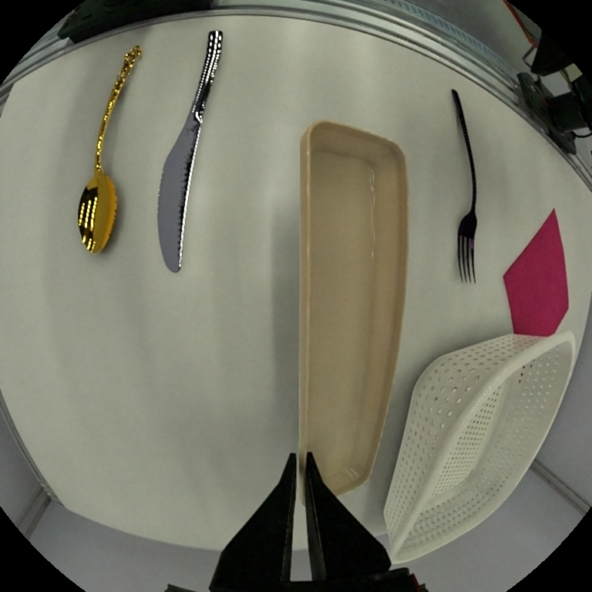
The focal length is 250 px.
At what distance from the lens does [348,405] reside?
0.127 meters

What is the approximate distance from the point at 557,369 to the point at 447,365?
18.5cm

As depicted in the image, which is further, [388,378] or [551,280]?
[551,280]

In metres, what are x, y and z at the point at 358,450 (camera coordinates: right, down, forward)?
(0.040, 0.099, 0.136)

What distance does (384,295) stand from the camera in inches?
4.47

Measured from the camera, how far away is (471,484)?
0.268 meters

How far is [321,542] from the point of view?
0.054 metres

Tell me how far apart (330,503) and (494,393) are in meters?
0.307

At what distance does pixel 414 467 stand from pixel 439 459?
0.071 metres

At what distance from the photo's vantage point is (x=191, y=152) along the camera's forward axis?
0.151m

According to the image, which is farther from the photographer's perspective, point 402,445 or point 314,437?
point 402,445

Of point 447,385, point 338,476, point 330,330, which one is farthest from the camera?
point 447,385

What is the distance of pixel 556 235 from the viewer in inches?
8.80

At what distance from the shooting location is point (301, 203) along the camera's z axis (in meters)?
0.083

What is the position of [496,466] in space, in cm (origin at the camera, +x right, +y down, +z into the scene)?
(32.0, 27.3, 24.1)

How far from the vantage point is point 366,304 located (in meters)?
0.117
